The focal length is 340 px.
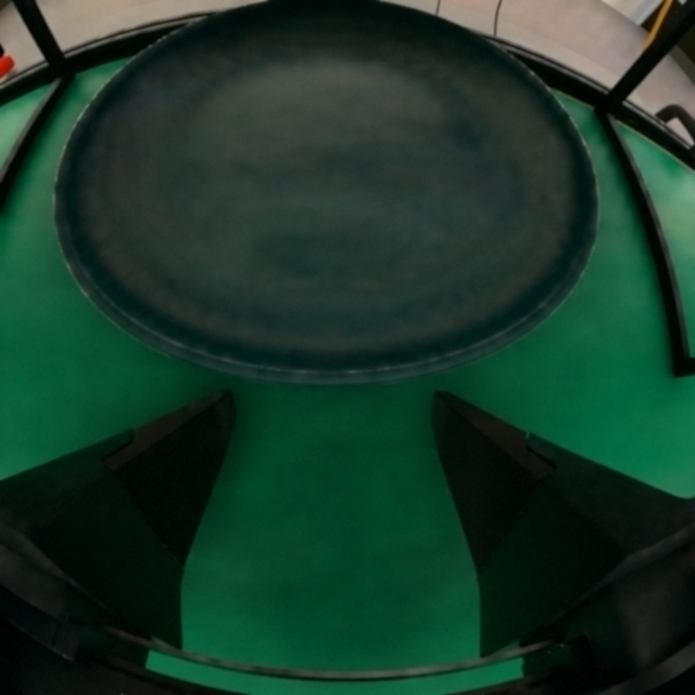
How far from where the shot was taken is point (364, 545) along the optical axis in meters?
0.11

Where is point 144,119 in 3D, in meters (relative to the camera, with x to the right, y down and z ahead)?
(-0.087, -0.098, 0.106)

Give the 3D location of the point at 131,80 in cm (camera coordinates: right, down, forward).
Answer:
(-9.5, -11.7, 9.7)

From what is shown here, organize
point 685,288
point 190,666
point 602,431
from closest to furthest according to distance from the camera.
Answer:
point 190,666 < point 602,431 < point 685,288

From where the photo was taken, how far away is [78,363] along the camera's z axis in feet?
0.35

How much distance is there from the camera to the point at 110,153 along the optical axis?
0.317ft

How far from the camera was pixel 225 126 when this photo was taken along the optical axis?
0.372 ft

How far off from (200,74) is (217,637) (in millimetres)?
246

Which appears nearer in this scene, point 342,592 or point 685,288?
point 342,592

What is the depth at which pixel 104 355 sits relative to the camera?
10.9 centimetres

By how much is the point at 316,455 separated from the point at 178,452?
2.13 inches

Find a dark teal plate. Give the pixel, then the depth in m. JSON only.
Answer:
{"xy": [193, 172], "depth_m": 0.107}

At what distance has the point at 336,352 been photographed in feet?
0.28

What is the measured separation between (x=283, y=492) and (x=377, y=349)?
61mm

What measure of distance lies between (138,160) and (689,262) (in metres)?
0.34

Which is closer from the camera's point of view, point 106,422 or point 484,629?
point 484,629

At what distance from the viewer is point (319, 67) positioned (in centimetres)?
12.7

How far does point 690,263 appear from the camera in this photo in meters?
0.16
